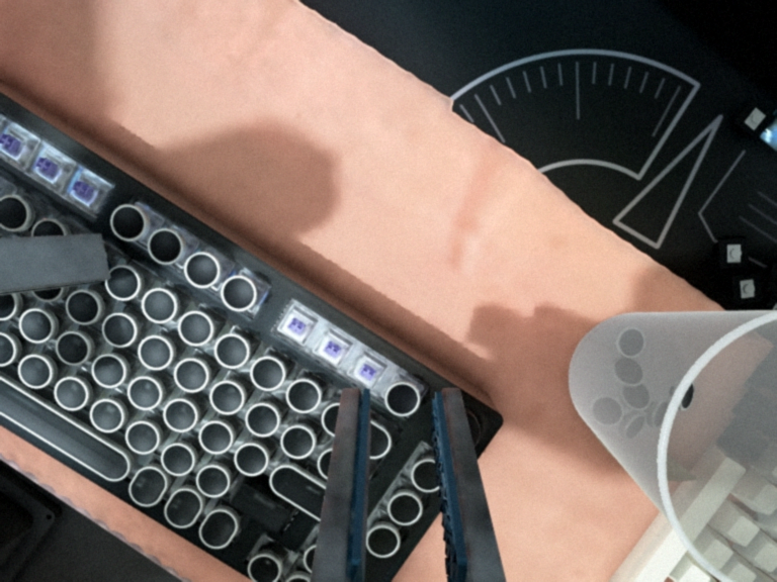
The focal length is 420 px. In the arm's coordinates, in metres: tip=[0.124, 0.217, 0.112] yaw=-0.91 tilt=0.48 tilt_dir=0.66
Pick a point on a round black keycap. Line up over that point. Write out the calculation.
Round black keycap: pixel (240, 298)
Where the gripper would land: (397, 368)
Gap right in the image ≈ -0.071 m
Gap up in the image ≈ 0.035 m
Image right, in the arm's axes = (cos(yaw), sin(yaw)) = (cos(-0.91), sin(-0.91)) = (0.614, -0.790)
Image up, in the arm's axes = (-sin(yaw), cos(yaw)) = (0.790, 0.614)
Move = gap right * image right + gap up * image up = -0.071 * (0.614, -0.790) + 0.035 * (0.790, 0.614) = (-0.016, 0.078) m
Goal = tip + move = (0.124, 0.217) + (-0.016, 0.078) = (0.108, 0.295) m
Length of the move = sqrt((-0.016)^2 + 0.078^2) = 0.080 m
Lined up to begin with (within 0.02 m)? 0.080 >= 0.02, so no
